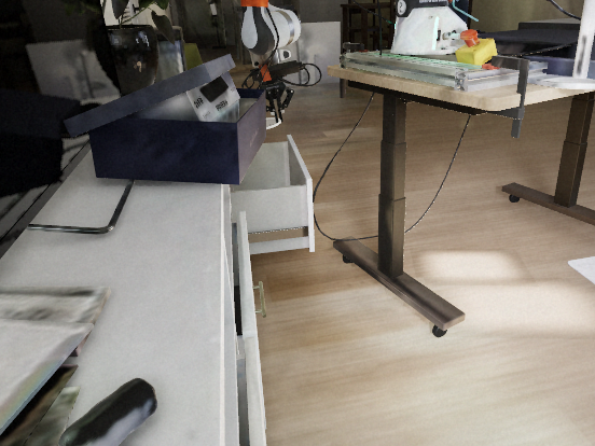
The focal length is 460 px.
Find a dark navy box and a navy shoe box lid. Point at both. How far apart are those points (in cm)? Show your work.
Dark navy box: pixel (115, 155), depth ≈ 83.0 cm
Navy shoe box lid: pixel (118, 111), depth ≈ 79.8 cm
Difference across the image ≈ 7.6 cm
Depth difference = 83.0 − 79.8 = 3.2 cm
Total distance = √(difference across the image² + depth difference²) = √(7.6² + 3.2²) = 8.2 cm
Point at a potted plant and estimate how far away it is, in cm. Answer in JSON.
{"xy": [138, 38], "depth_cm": 134.6}
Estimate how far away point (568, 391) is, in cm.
113.9
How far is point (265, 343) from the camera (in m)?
1.327
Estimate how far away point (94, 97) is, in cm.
101.5
